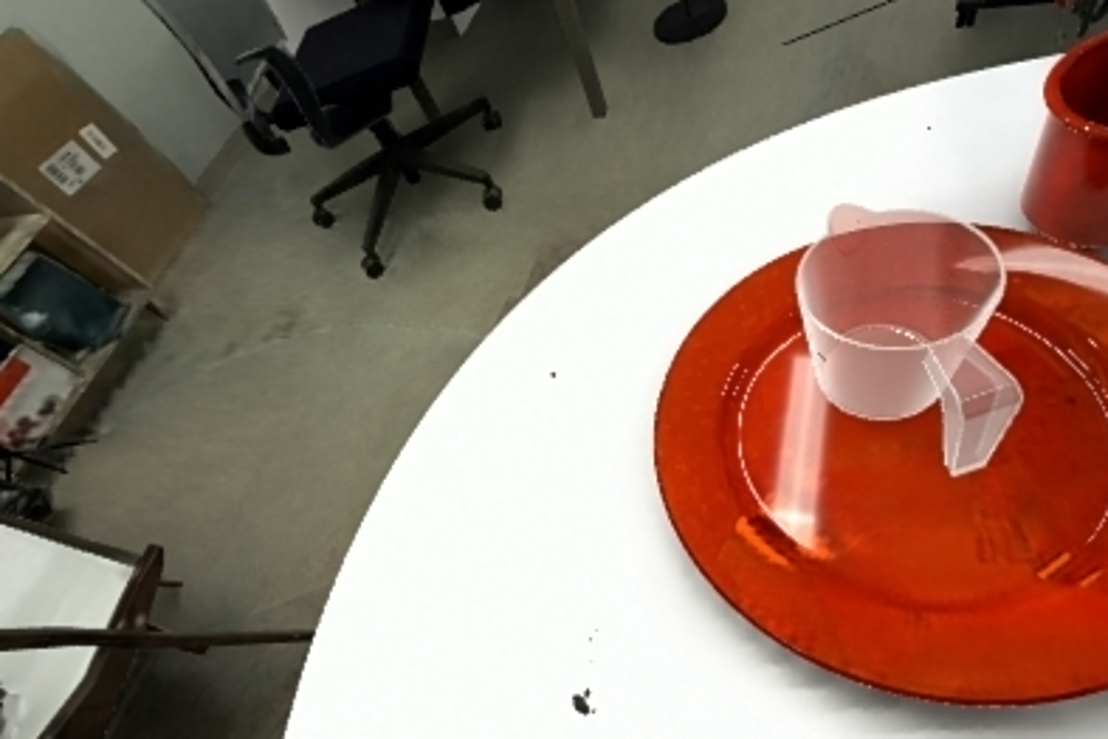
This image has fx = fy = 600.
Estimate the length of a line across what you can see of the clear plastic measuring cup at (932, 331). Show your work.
Physical size ≈ 10.7 cm
Edge pixels: (803, 256), (1017, 382)
Size in the image = √((1017 - 803)² + (382 - 256)²) = 248 px
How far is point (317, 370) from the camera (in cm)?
169.1
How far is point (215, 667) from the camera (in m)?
1.295
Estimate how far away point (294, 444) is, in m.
1.568
